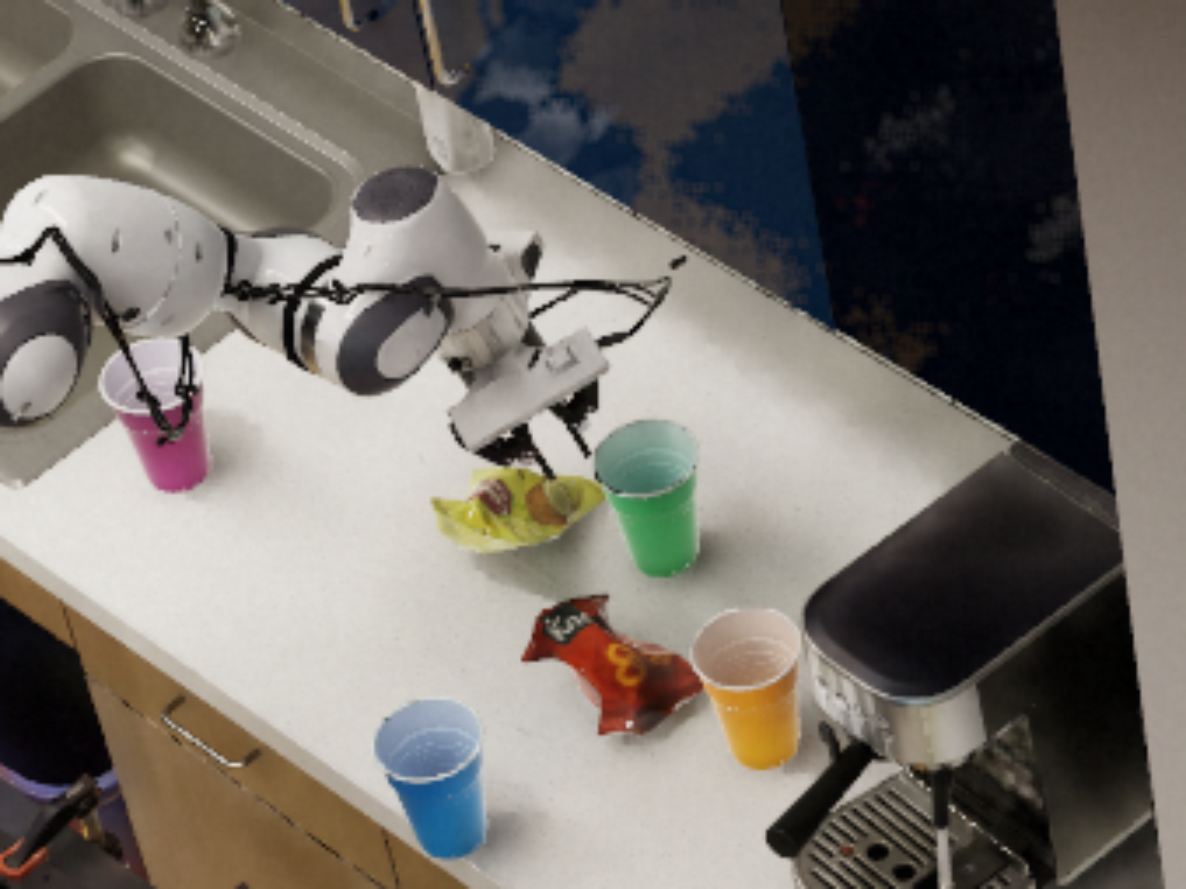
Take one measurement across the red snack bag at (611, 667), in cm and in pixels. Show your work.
Real size ≈ 13.0 cm
Edge pixels: (550, 609), (664, 717)
Size in the image = √((664 − 550)² + (717 − 609)²) = 157 px
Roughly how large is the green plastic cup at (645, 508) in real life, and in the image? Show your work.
Real size ≈ 13.1 cm
Edge pixels: (645, 420), (645, 573)
Size in the image = 573 − 420 = 153 px
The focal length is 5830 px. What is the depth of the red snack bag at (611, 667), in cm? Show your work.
Distance from the camera = focal length × real size / size in the image = 5830 × 13.0 / 157 = 482.7 cm
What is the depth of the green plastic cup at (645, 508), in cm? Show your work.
Distance from the camera = focal length × real size / size in the image = 5830 × 13.1 / 153 = 499.2 cm
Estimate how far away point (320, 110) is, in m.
5.436
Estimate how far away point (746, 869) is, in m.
4.726
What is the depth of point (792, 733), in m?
4.780
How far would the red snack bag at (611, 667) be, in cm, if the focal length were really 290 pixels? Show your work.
Distance from the camera = focal length × real size / size in the image = 290 × 13.0 / 157 = 24.0 cm
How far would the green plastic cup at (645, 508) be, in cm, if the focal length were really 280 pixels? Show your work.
Distance from the camera = focal length × real size / size in the image = 280 × 13.1 / 153 = 24.0 cm
